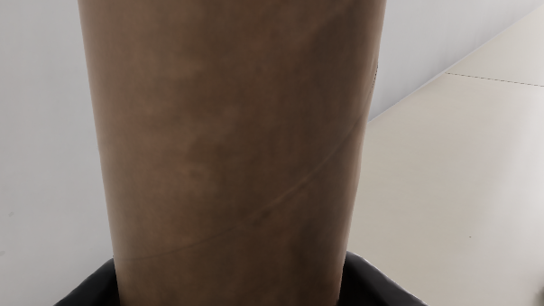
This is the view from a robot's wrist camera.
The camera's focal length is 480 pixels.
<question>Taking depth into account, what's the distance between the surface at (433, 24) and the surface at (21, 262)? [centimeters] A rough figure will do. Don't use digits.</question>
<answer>sixty-seven centimetres</answer>
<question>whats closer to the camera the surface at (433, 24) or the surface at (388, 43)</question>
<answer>the surface at (388, 43)</answer>
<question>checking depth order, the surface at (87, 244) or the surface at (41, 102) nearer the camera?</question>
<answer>the surface at (41, 102)</answer>
